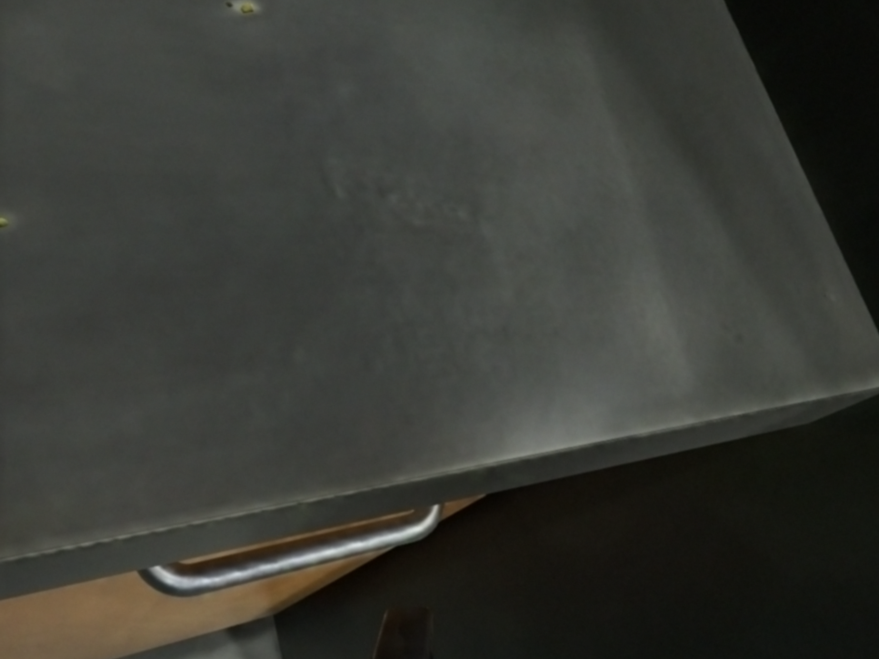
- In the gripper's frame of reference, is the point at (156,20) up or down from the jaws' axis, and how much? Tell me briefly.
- You need 5.7in up.
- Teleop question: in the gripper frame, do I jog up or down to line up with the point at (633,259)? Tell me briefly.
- Move the gripper up.
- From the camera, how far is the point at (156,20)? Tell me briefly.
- That's 6.8in.
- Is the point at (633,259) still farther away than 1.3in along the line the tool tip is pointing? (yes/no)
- Yes.
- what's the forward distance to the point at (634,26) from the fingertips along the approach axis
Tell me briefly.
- Something like 4.3in.
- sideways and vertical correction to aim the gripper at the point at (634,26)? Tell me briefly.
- Shift it 2.8in right and 6.8in up.
